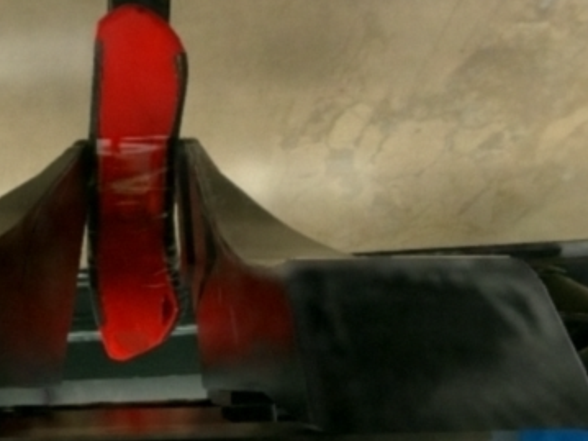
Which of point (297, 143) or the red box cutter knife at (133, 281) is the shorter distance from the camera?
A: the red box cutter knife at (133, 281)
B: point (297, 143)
A

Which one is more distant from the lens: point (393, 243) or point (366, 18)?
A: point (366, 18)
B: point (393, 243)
B

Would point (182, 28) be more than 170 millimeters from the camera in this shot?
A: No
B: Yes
B

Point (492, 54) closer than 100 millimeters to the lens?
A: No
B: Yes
A

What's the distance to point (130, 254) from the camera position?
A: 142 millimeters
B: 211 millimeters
A

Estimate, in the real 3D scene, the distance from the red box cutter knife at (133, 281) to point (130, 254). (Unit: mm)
12 millimeters

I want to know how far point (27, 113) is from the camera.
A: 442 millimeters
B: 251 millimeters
B

